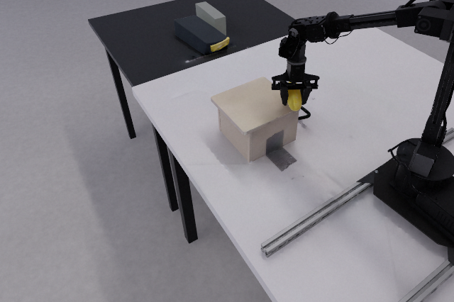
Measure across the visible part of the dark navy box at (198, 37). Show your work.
Real size ≈ 10.8 cm
Endpoints: (192, 46), (208, 23)
Apparent size = sqrt((208 - 192)^2 + (46 - 23)^2) = 28 px
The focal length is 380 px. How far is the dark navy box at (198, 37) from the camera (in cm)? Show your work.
Distance from the camera = focal length * real size / apparent size = 380 * 10.8 / 28 = 146.6 cm
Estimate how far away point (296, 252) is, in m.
0.690
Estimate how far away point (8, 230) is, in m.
1.515
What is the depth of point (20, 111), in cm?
208.7
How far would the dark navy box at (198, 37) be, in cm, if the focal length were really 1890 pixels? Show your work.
Distance from the camera = focal length * real size / apparent size = 1890 * 10.8 / 28 = 729.0 cm
